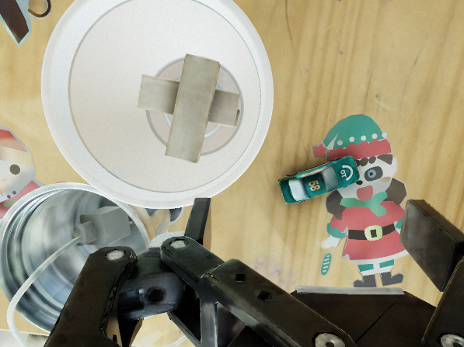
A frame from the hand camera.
find the forward offset of the surface at column 54, row 298 from the fingertips along the approach axis
I need it in mm. Tell me briefly. The surface at column 54, row 298: 36 mm.
find the forward offset of the wooden block located at column 183, row 126 from the fingertips along the approach axis
I need it in mm. Tell me briefly. The wooden block located at column 183, row 126: 103 mm.
find the forward offset of the surface at column 29, row 8 from the fingertips along the approach axis
I need it in mm. Tell me briefly. The surface at column 29, row 8: 180 mm.
find the forward offset of the charger from the fingertips along the approach axis
I need it in mm. Tell me briefly. The charger: 95 mm.
find the forward offset of the green toy car located at column 347, row 171 from the fingertips along the approach axis
I need it in mm. Tell me briefly. The green toy car located at column 347, row 171: 133 mm.
find the forward offset of the white cable located at column 11, row 317 from the fingertips along the approach axis
I need it in mm. Tell me briefly. The white cable located at column 11, row 317: 14 mm.
